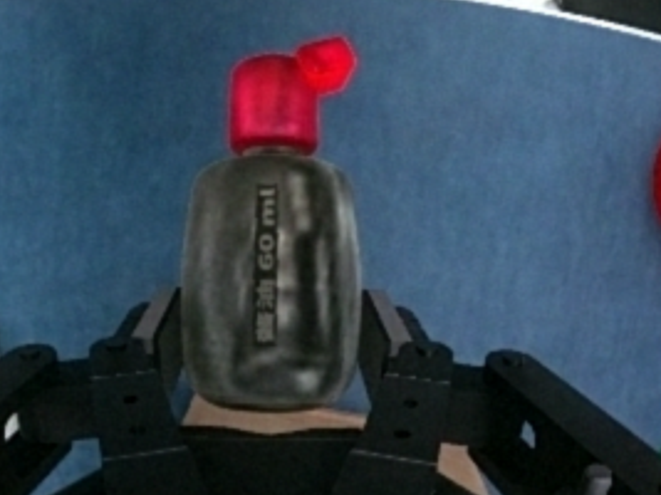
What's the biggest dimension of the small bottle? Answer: 100 millimetres or so.
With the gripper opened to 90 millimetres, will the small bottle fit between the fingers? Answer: Yes
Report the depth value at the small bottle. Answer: The small bottle sits about 136 millimetres away.
